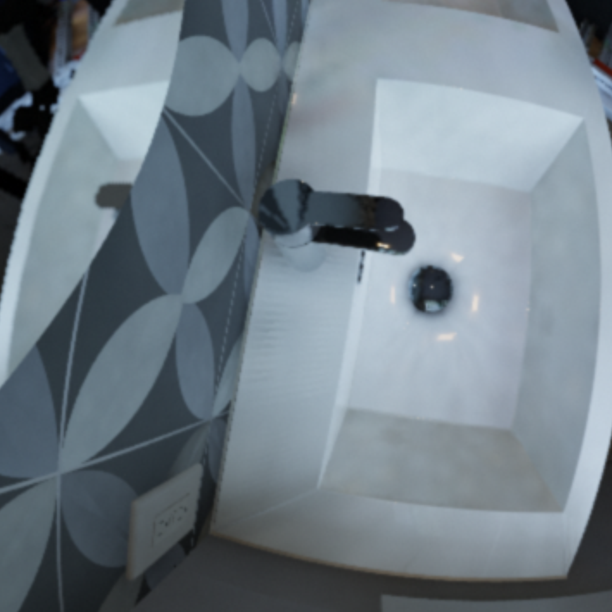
Is the surface at (604, 254) in front of the surface at (206, 581), as seen from the camera? True or false?
false
Is the surface at (23, 507) in front of the surface at (411, 168), as seen from the camera? True or false?
true
Is the surface at (454, 568) in front of the surface at (18, 524), as seen from the camera? True or false?
false
For this image, determine the depth of the surface at (154, 337). Use centimeters.
24.8
